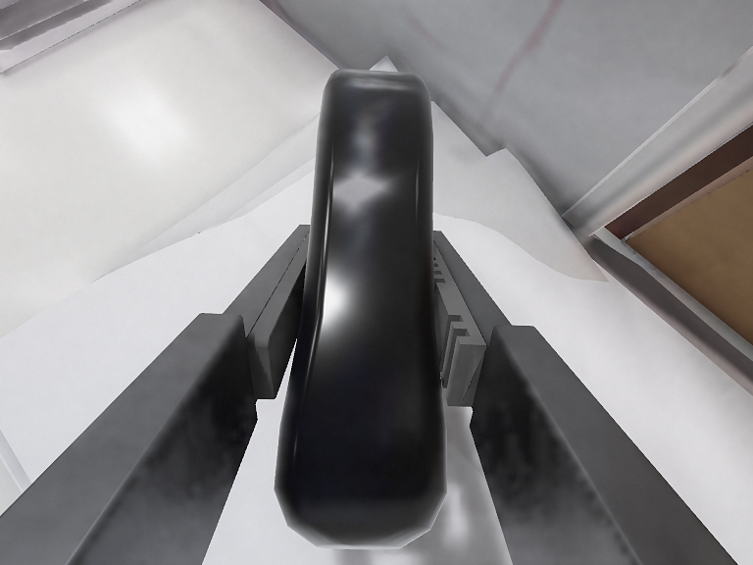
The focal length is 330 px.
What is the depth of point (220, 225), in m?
0.143
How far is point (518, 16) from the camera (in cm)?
12.0
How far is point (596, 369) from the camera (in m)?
0.136
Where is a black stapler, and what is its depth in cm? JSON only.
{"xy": [368, 273], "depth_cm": 5.8}
